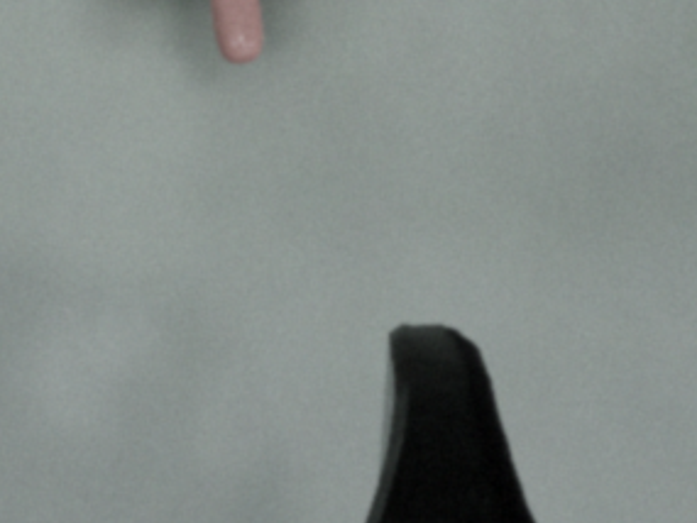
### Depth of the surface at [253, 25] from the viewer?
31.7 cm.

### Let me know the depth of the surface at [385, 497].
8.5 cm.

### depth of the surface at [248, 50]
31.7 cm.

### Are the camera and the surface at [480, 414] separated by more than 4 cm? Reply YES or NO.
YES.

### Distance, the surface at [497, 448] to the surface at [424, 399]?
0.8 cm.

